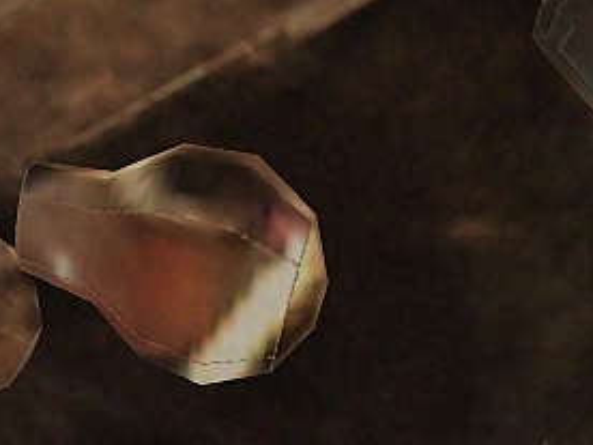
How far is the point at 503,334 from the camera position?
0.14 meters

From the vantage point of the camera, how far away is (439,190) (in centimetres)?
13.1

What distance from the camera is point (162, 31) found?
14.1 centimetres

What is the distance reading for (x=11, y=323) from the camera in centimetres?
15.7

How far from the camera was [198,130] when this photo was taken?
0.494ft

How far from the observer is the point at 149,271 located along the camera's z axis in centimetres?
10.5

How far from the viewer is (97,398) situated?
19.5 cm

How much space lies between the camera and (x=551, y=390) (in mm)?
143

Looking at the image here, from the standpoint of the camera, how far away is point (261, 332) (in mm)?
107
